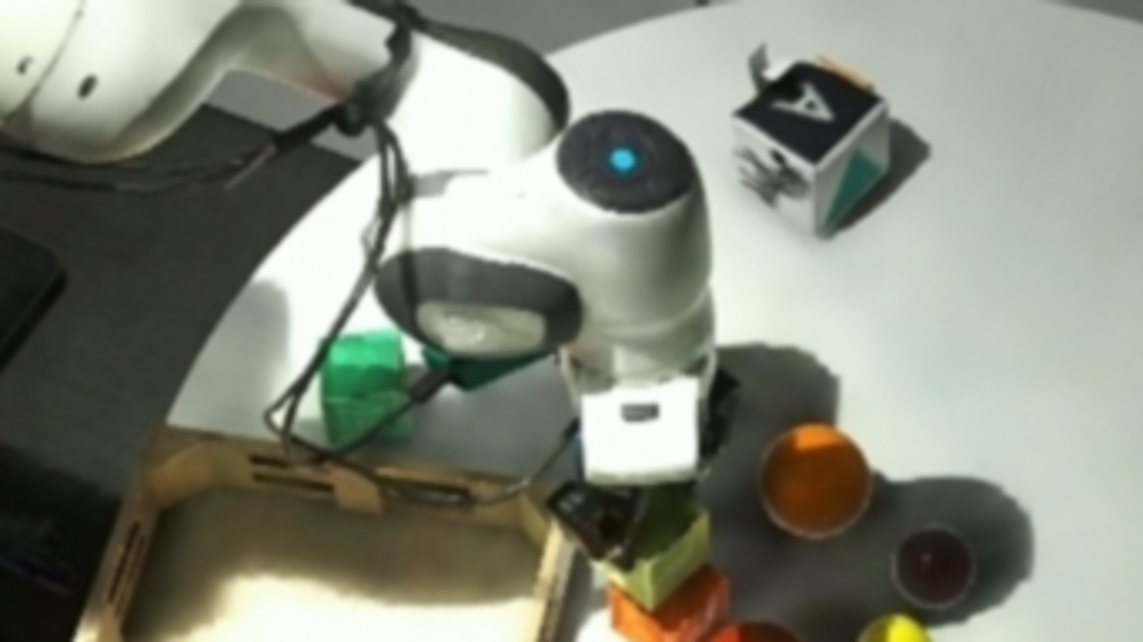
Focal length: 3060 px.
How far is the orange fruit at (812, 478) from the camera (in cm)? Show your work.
True span ≈ 7.1 cm
Edges: (775, 441), (855, 521)
Span in the image = √((855 − 775)² + (521 − 441)²) = 113 px
Depth = focal length × true span / span in the image = 3060 × 7.1 / 113 = 192.3 cm
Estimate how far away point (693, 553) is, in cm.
185.0
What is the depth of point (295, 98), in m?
3.03
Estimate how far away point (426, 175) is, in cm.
158.2
